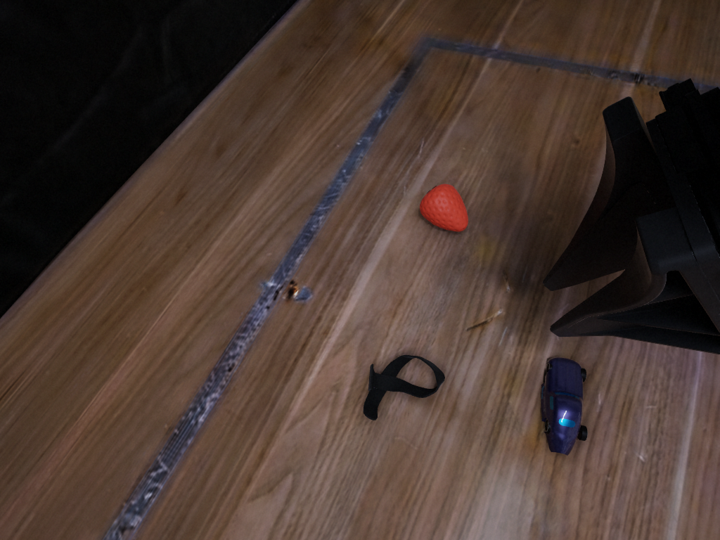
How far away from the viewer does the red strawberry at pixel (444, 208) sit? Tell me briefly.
39.1 cm from the camera.
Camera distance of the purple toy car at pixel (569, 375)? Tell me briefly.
Close to 32.3 cm.
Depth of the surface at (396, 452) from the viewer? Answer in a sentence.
I'd say 32.3 cm.
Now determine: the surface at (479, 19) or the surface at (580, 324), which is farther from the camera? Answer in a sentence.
The surface at (479, 19) is the more distant one.
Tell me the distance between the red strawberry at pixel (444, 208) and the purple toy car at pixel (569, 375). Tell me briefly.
approx 18.0 cm
